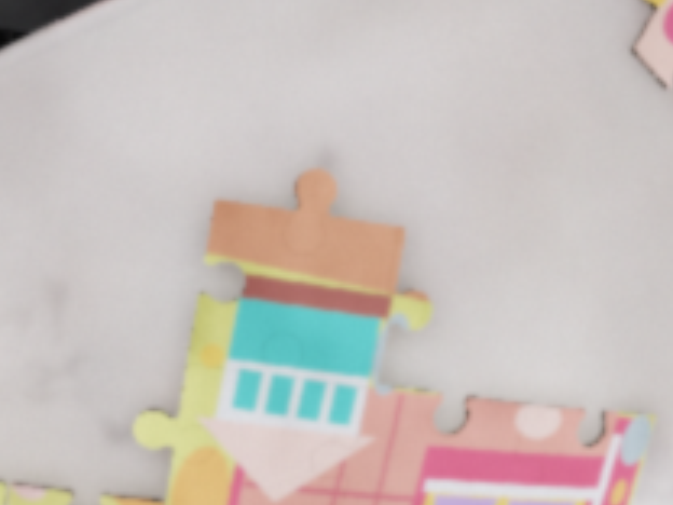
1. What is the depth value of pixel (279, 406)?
20 centimeters
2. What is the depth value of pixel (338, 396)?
21 centimeters
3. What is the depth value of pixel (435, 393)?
21 centimeters
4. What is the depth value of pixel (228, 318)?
20 centimeters
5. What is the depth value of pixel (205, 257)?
19 centimeters
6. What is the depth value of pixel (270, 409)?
20 centimeters
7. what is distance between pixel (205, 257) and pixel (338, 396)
6 centimeters
